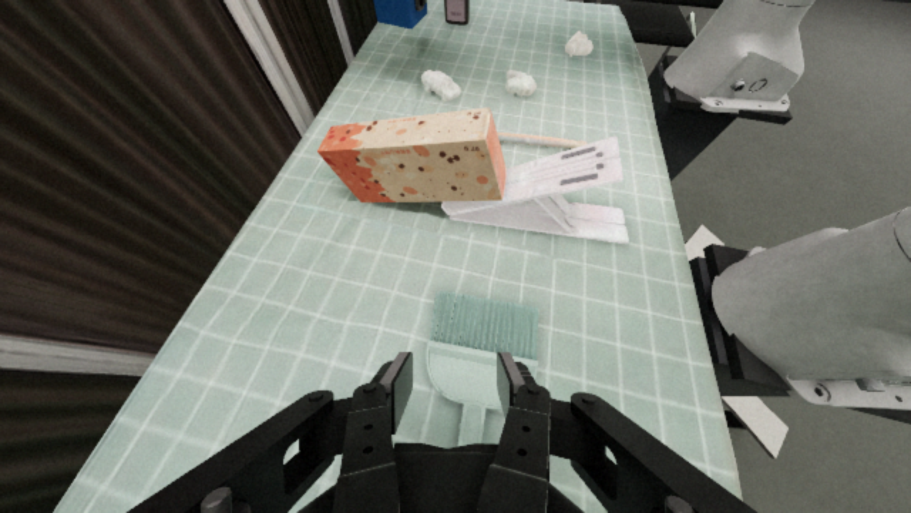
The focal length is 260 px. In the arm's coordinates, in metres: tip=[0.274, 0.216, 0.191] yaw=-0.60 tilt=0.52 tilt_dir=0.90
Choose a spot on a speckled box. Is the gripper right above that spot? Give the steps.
Speckled box: at (372, 167)
Spot straight below the gripper: (452, 383)
Error right in the picture ≈ -0.102 m
Error up in the picture ≈ 0.233 m
Picture right, in the arm's axes = (cos(yaw), sin(yaw)) = (cos(-0.60), sin(-0.60)) = (0.825, -0.565)
Picture up, in the arm's axes = (-sin(yaw), cos(yaw)) = (0.565, 0.825)
Move = error right · picture right + error up · picture up = -0.102 · (0.825, -0.565) + 0.233 · (0.565, 0.825) = (0.047, 0.250) m
Goal = tip + move = (0.274, 0.216) + (0.047, 0.250) = (0.321, 0.466) m
Distance to move = √(0.047² + 0.250²) = 0.254 m
Lined up (within 0.02 m)? 0.254 ≥ 0.02, so no
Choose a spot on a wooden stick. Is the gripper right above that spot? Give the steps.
Wooden stick: at (560, 143)
Spot straight below the gripper: (452, 383)
Error right in the picture ≈ 0.175 m
Error up in the picture ≈ 0.366 m
Picture right, in the arm's axes = (cos(yaw), sin(yaw)) = (cos(-0.60), sin(-0.60)) = (0.825, -0.565)
Picture up, in the arm's axes = (-sin(yaw), cos(yaw)) = (0.565, 0.825)
Move = error right · picture right + error up · picture up = 0.175 · (0.825, -0.565) + 0.366 · (0.565, 0.825) = (0.351, 0.203) m
Goal = tip + move = (0.274, 0.216) + (0.351, 0.203) = (0.625, 0.419) m
Distance to move = √(0.351² + 0.203²) = 0.405 m
Lined up (within 0.02 m)? 0.405 ≥ 0.02, so no
